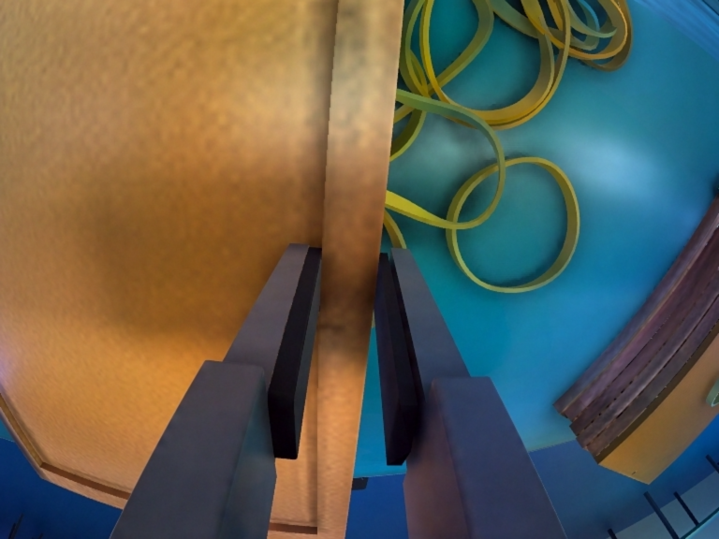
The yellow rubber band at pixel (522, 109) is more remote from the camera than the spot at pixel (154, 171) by 2.4 inches.
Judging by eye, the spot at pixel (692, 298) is 7.0 inches from the camera.
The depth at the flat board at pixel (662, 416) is 7.0 inches.
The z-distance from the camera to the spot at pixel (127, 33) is 2.2 inches.
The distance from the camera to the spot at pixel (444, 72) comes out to 5.2 inches.
